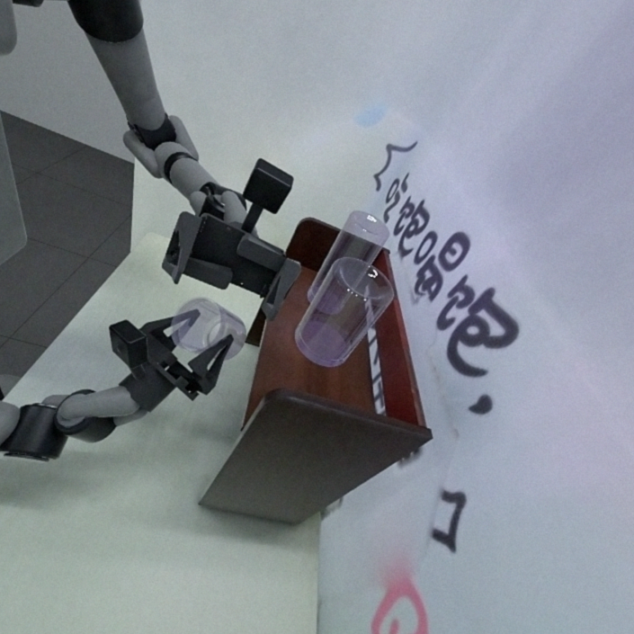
Operator: How far away from the viewer does the short clear plastic jar at pixel column 200, row 334 sit?
A. 285 millimeters
B. 446 millimeters
Robot: B
Operator: Distance of the wide tall clear container at pixel column 333, row 321 from the lens?
A. 93 millimeters
B. 42 millimeters
C. 203 millimeters
D. 445 millimeters
Robot: D
Operator: What's the straight distance from the spot at column 88, row 602 over to the spot at column 329, row 481?
A. 164 millimeters
B. 358 millimeters
Robot: B
Operator: depth from camera for the spot at column 275, row 339
A. 501 millimeters
B. 1033 millimeters
Robot: A
